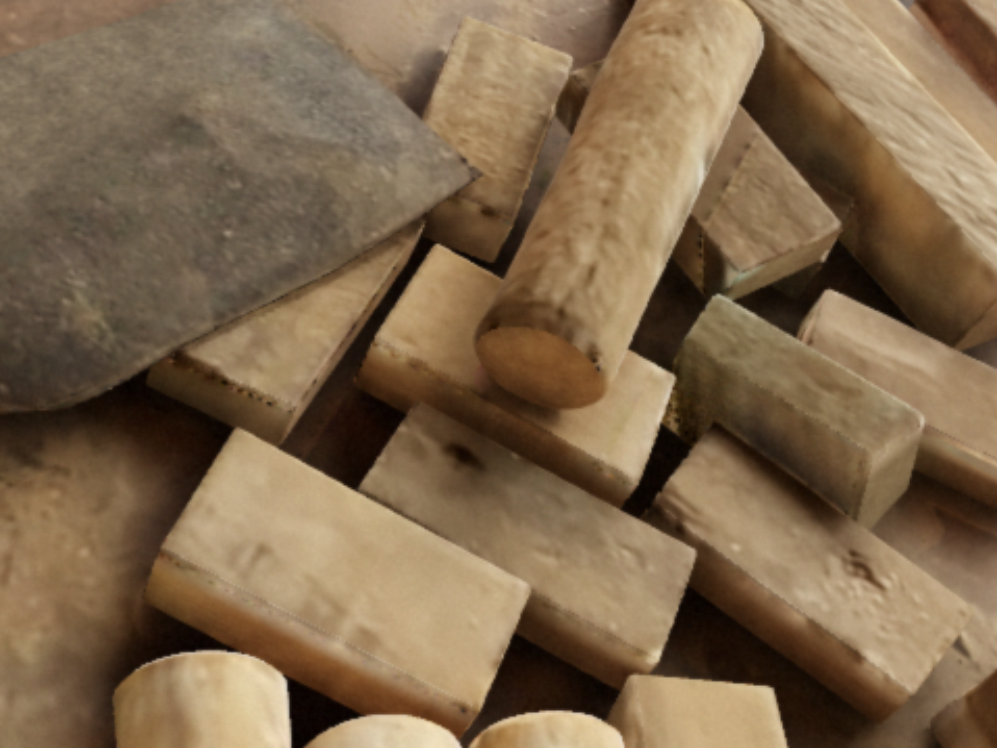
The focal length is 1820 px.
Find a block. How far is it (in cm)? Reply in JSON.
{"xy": [354, 580], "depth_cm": 24.0}
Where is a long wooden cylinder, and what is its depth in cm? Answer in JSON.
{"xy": [619, 232], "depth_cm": 26.5}
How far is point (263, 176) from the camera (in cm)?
28.5
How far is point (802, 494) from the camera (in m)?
0.279
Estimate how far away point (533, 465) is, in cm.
26.5
